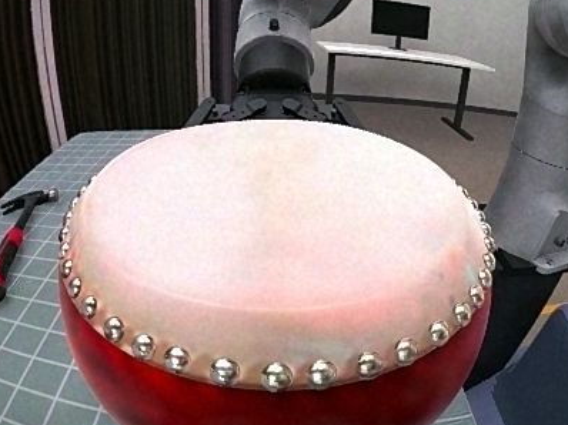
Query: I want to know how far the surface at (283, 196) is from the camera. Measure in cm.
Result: 15.2cm
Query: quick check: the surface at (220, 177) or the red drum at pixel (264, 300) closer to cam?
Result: the red drum at pixel (264, 300)
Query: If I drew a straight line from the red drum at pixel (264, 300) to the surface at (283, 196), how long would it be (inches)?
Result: 2.4in
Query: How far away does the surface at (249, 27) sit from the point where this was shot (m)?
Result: 0.348m
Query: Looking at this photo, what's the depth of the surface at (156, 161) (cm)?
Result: 17.7cm
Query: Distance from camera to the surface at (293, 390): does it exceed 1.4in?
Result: yes
